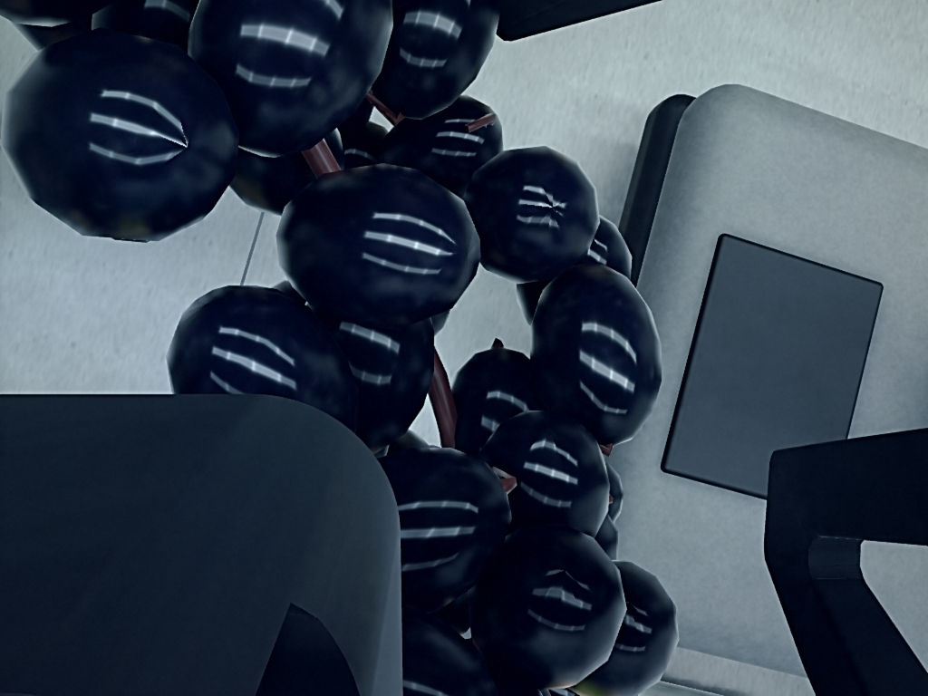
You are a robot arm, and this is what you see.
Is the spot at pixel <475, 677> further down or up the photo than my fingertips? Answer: The spot at pixel <475, 677> is further down in the photo.
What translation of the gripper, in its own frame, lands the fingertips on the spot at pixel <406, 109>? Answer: That's 0.0 inches to the left, 1.9 inches up and 0.7 inches forward.
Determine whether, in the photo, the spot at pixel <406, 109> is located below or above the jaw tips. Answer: In the photo, the spot at pixel <406, 109> is above the jaw tips.
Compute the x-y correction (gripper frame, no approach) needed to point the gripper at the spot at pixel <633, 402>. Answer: The alignment correction needed for the spot at pixel <633, 402> in the gripper's frame is 1.2 inches to the right and 0.4 inches up.
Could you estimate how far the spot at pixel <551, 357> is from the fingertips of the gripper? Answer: roughly 1.1 inches
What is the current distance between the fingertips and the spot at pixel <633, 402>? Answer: The gap is 1.3 inches.
